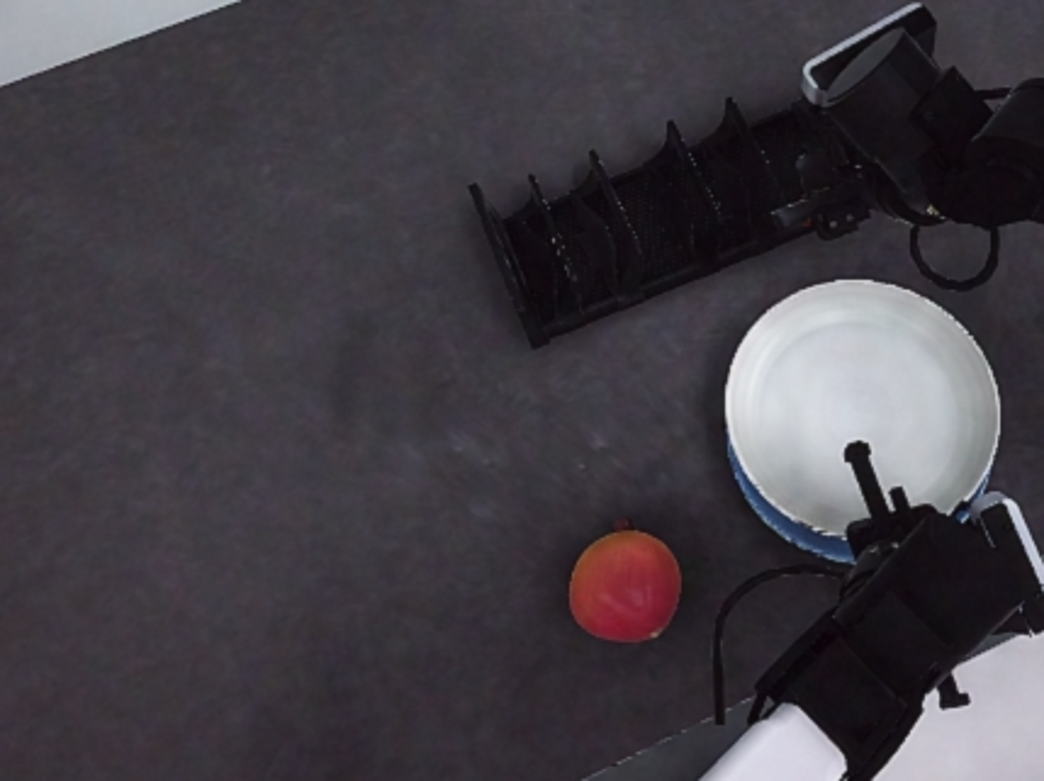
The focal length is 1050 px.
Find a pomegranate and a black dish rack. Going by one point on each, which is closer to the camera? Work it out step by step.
Pomegranate: at (624, 563), depth ≈ 71.6 cm
Black dish rack: at (626, 254), depth ≈ 88.7 cm
Depths: 71.6 < 88.7
Answer: pomegranate
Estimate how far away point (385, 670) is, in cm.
76.1
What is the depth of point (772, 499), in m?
0.735
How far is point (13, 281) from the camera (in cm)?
90.7
